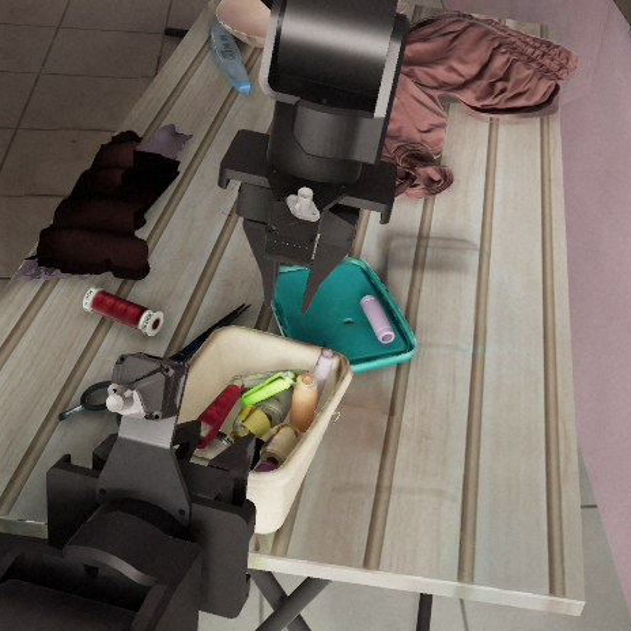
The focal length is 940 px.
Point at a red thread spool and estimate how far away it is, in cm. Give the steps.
Position in the image: (138, 316)
Endpoints: (85, 296), (161, 326)
Apparent size = √((161 − 85)² + (326 − 296)²) = 82 px
Physical size ≈ 6.1 cm
Distance = focal length × physical size ÷ apparent size = 940 × 6.1 ÷ 82 = 69.9 cm
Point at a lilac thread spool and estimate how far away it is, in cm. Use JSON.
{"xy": [373, 310], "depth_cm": 72.7}
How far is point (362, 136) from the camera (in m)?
0.53
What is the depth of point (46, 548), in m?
0.41
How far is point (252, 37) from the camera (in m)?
1.06
